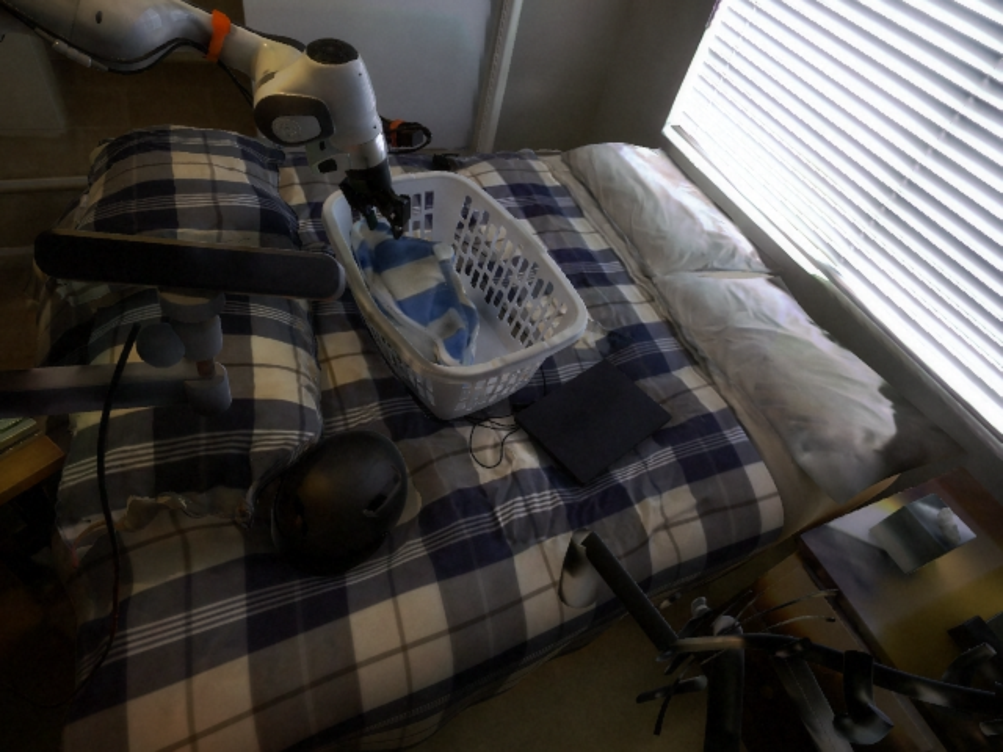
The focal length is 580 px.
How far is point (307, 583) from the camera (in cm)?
100.4
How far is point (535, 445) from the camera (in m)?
1.314
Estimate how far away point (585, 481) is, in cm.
123.9
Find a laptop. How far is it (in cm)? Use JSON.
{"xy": [597, 406], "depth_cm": 139.9}
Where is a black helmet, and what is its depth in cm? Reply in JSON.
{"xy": [328, 505], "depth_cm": 97.4}
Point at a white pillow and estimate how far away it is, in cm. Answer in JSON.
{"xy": [651, 180], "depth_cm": 195.1}
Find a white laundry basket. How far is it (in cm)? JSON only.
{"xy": [499, 354], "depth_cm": 144.5}
